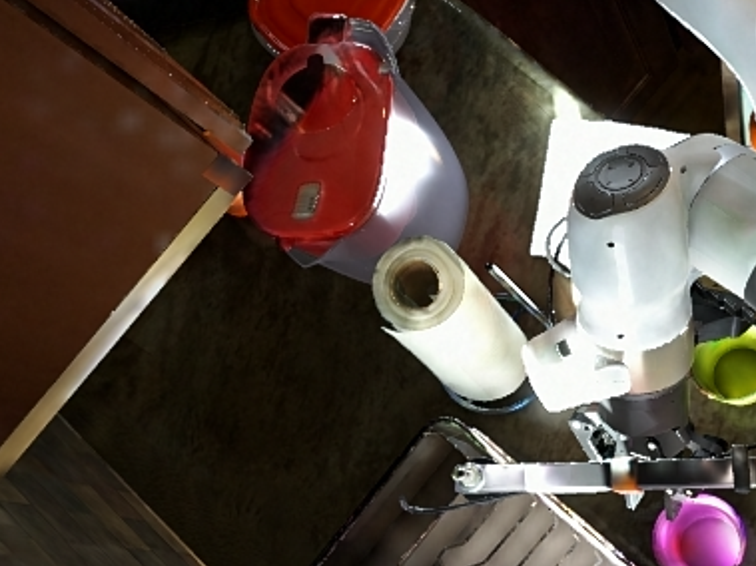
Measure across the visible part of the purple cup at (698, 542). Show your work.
True span ≈ 8.4 cm
Endpoints: (658, 563), (741, 521)
Span in the image = √((741 − 658)² + (563 − 521)²) = 93 px
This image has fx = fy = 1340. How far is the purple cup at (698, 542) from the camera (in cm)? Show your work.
Distance from the camera = focal length × true span ÷ span in the image = 1340 × 8.4 ÷ 93 = 121.0 cm
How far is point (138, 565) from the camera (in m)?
1.296
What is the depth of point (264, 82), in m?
1.198
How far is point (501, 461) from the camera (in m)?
1.238
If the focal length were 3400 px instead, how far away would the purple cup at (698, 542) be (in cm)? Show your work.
Distance from the camera = focal length × true span ÷ span in the image = 3400 × 8.4 ÷ 93 = 307.1 cm
